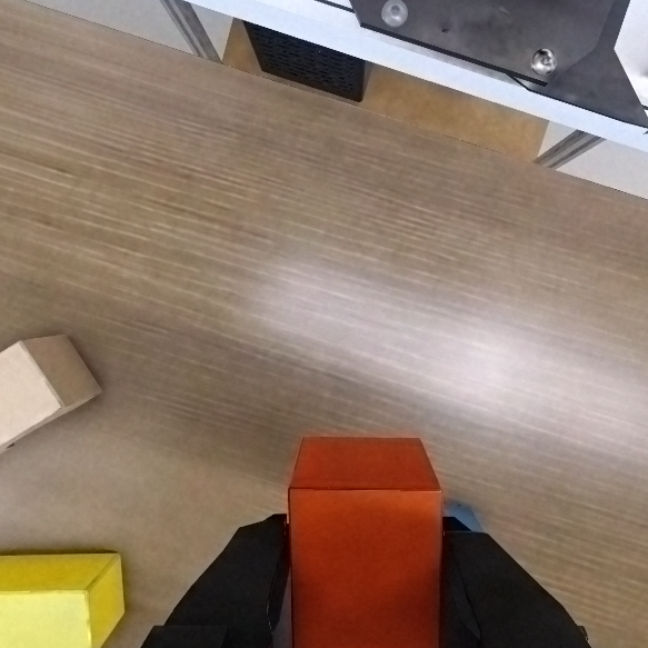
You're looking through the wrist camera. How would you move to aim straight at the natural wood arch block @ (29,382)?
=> Left 4.8 inches / up 1.1 inches.
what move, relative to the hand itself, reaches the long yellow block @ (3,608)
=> Left 5.4 inches / down 2.4 inches / forward 2.7 inches.
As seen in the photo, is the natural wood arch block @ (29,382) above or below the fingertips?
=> Above.
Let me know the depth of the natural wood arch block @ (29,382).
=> Approximately 6.9 inches.
